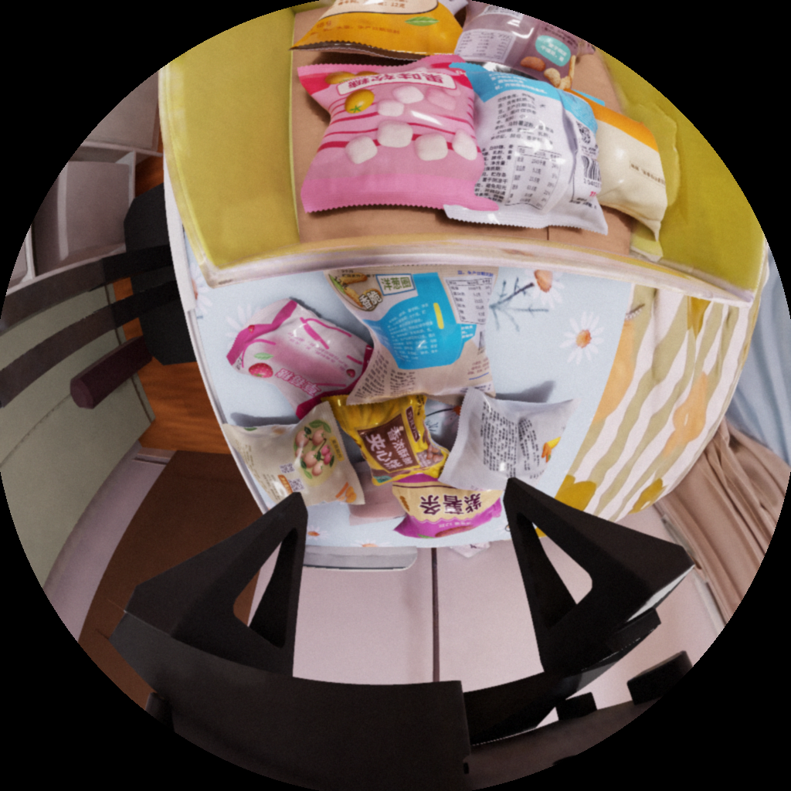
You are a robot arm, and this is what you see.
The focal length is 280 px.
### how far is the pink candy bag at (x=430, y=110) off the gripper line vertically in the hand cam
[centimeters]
up: 17.1 centimetres

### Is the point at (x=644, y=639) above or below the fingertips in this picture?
below

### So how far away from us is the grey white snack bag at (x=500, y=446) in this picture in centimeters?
18.8 centimetres

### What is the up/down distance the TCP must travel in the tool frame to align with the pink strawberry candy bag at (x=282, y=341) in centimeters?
up: 4.2 centimetres

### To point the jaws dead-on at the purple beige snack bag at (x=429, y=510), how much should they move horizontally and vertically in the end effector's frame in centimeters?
right: 3.1 centimetres, down: 11.9 centimetres

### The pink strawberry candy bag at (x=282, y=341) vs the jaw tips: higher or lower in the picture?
higher

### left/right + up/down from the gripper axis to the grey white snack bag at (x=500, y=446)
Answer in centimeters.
right: 7.3 centimetres, down: 2.9 centimetres

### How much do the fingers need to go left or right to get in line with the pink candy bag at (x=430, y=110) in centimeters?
right: 1.4 centimetres

